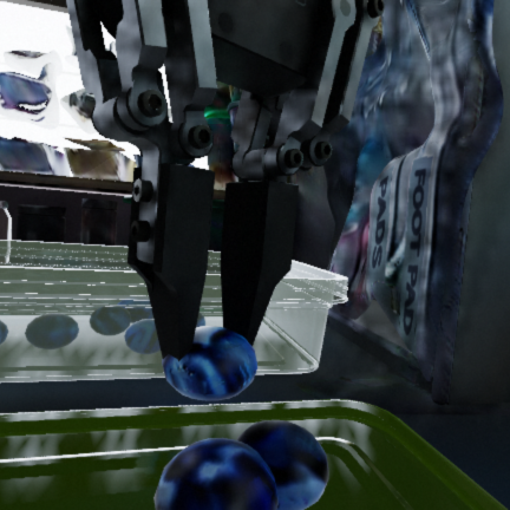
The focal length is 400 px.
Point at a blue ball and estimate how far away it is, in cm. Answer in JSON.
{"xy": [202, 368], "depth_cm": 10.3}
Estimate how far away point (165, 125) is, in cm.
9.5
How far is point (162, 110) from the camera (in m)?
0.08
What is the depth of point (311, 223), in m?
0.46
